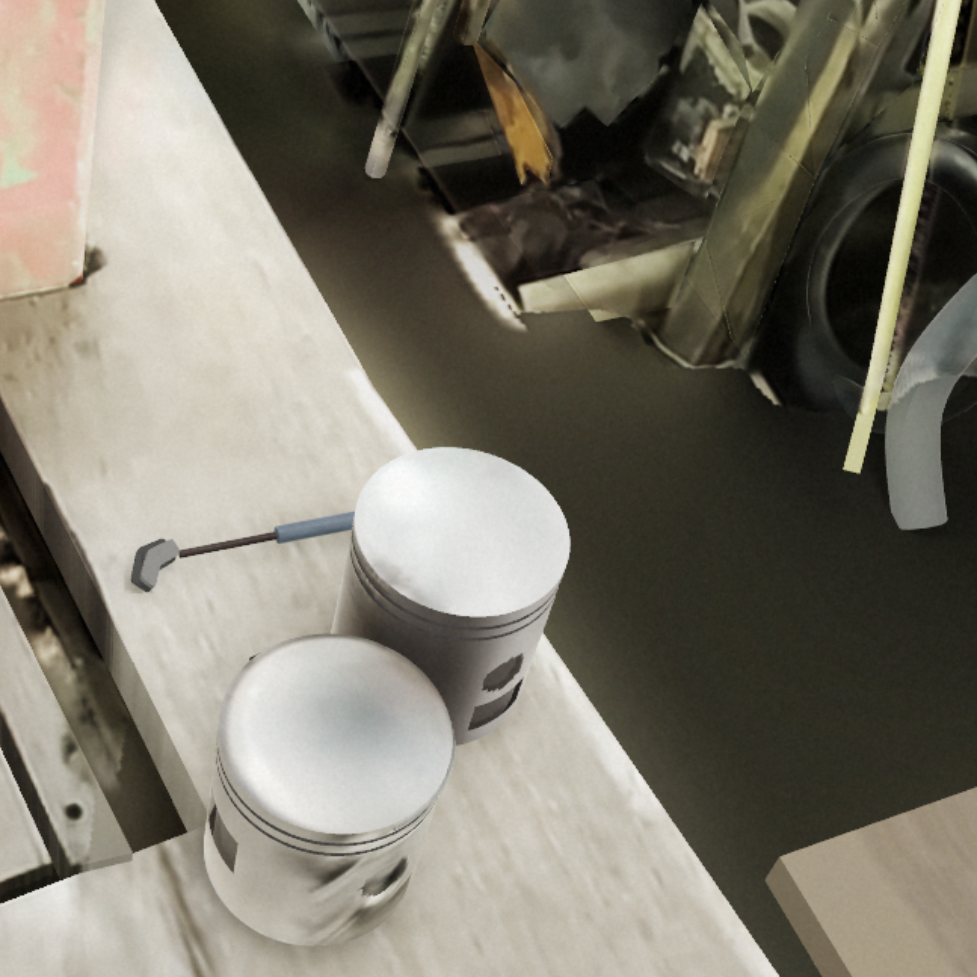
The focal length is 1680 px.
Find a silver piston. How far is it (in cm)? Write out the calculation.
Position in the image: (345, 850)
Edges: (310, 946), (349, 635)
Span in pixels = √((349 - 310)² + (946 - 635)²) = 313 px
True span ≈ 9.5 cm
Depth = focal length · true span / span in pixels = 1680 · 9.5 / 313 = 51.0 cm
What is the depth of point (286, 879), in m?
0.481
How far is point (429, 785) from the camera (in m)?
0.473
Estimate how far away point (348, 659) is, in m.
0.493
